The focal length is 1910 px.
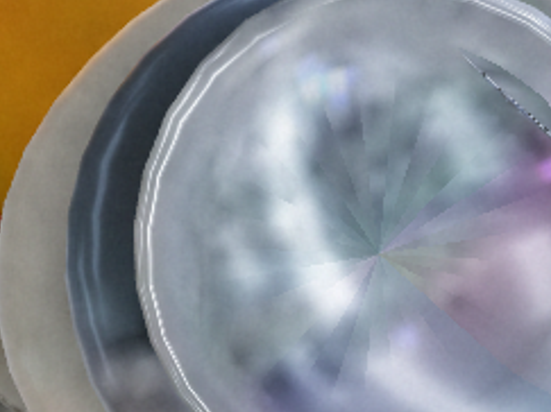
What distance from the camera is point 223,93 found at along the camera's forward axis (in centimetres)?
15.9

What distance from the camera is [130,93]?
0.17 m

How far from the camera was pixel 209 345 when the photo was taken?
0.525 ft

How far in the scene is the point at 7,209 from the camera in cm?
19.8

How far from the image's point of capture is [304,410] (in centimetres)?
16.3

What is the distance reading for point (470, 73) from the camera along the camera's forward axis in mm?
165

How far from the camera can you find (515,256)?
0.17 m

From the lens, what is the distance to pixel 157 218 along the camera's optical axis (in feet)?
0.51

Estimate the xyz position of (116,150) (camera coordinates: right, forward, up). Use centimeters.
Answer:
(-1.4, 17.4, 0.5)

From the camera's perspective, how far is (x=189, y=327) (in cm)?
15.8

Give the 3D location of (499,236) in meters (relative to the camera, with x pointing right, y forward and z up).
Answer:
(0.019, 0.168, -0.003)

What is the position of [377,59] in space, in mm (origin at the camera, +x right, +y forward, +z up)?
(9, 165, 12)
